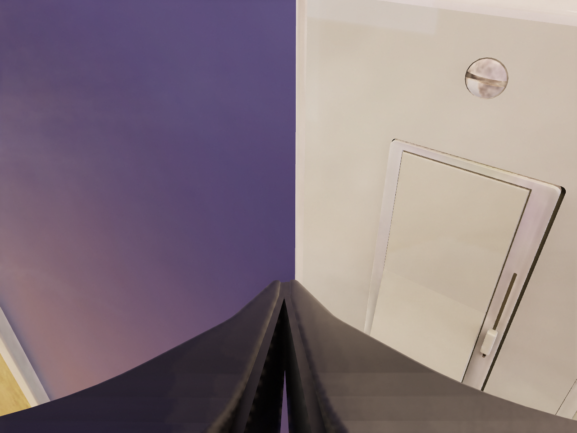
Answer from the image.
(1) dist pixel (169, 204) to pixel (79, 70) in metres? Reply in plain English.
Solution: The distance separating pixel (169, 204) and pixel (79, 70) is roughly 0.055 m.
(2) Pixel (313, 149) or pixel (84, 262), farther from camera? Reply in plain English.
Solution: Of pixel (313, 149) and pixel (84, 262), the more distant from the viewpoint is pixel (84, 262).
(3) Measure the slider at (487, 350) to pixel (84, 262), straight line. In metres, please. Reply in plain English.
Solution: In the real scene, the slider at (487, 350) and pixel (84, 262) are separated by 0.214 m, point to point.
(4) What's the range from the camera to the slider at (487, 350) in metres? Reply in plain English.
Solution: The camera sees the slider at (487, 350) at a depth of 0.102 m.
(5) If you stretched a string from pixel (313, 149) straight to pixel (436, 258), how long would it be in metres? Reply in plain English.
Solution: Pixel (313, 149) and pixel (436, 258) are 0.036 m apart.
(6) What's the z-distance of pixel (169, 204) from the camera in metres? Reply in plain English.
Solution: In camera coordinates, pixel (169, 204) has a depth of 0.170 m.
